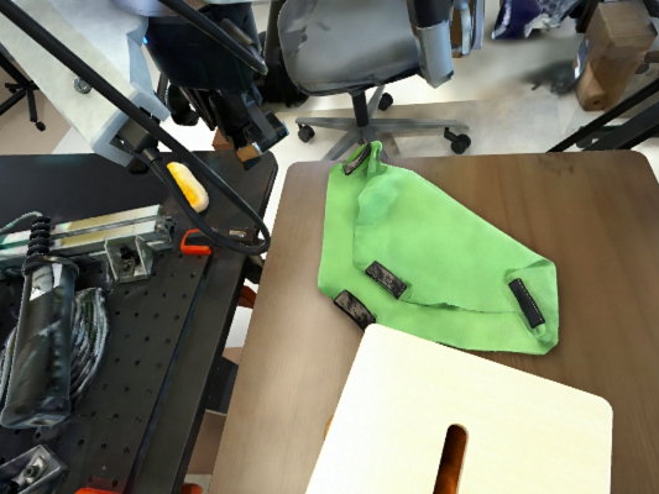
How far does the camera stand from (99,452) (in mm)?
329

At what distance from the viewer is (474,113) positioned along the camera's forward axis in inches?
58.69

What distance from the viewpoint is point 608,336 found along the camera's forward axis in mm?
317

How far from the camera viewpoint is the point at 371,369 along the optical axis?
0.23 m

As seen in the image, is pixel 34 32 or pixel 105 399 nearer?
pixel 34 32

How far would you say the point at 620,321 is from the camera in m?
0.32

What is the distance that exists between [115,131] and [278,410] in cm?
27.6

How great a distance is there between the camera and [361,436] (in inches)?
8.49

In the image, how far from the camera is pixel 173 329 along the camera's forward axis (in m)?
0.38

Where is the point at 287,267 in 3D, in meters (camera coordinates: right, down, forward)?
(-0.049, 0.024, 0.419)

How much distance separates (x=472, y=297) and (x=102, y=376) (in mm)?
389

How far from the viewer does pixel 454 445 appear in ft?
0.75

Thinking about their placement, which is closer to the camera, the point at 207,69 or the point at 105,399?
the point at 207,69

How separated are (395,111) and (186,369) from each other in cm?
150.1

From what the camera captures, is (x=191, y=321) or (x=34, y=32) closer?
(x=34, y=32)

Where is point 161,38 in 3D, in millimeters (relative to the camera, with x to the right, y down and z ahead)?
(-98, -121, 207)

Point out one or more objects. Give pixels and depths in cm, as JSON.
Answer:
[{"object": "green cloth", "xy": [391, 272], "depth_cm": 38.4}, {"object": "grey office chair", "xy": [312, 43], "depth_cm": 101.1}]

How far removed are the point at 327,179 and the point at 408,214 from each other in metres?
0.13
